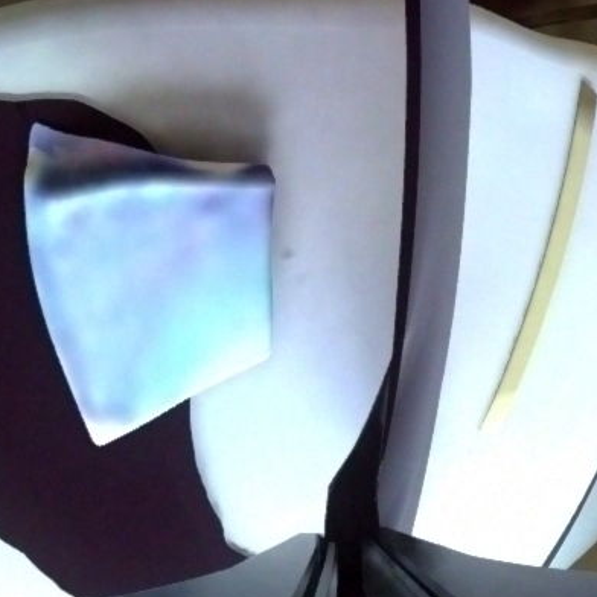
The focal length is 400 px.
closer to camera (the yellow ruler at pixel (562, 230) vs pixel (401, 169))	pixel (401, 169)
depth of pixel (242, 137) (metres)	0.149
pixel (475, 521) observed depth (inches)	13.2
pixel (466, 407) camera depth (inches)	10.1
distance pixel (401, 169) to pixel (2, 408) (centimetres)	21.7
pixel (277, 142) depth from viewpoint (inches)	6.1
